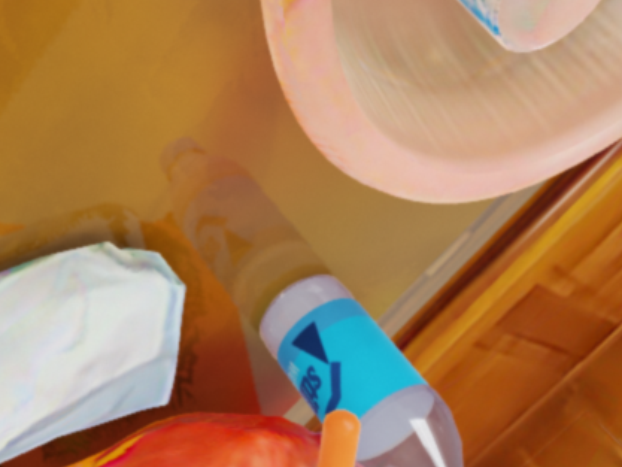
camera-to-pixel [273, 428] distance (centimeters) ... 41
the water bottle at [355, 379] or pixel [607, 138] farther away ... water bottle at [355, 379]
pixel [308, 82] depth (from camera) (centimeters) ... 23
